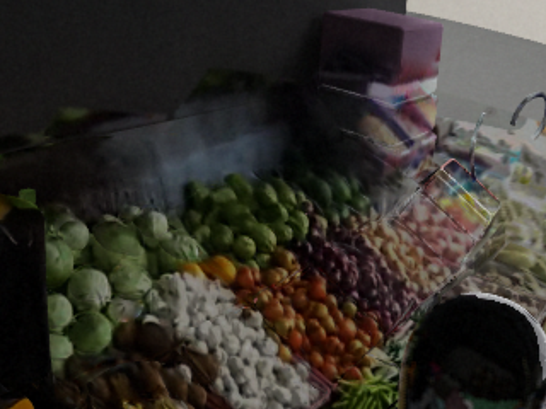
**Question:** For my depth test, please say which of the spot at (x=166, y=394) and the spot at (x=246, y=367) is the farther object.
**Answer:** The spot at (x=246, y=367).

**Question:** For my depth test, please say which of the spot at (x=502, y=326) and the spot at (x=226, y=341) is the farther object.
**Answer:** The spot at (x=226, y=341).

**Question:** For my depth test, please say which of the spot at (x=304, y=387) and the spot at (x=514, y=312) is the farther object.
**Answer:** The spot at (x=304, y=387).

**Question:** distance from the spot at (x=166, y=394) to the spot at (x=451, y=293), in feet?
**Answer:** 4.4 feet.

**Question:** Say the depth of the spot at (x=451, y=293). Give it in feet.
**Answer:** 7.9 feet.

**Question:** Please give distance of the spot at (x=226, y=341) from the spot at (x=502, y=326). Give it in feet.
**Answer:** 3.7 feet.

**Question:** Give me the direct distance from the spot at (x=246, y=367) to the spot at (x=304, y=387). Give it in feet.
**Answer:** 0.6 feet.

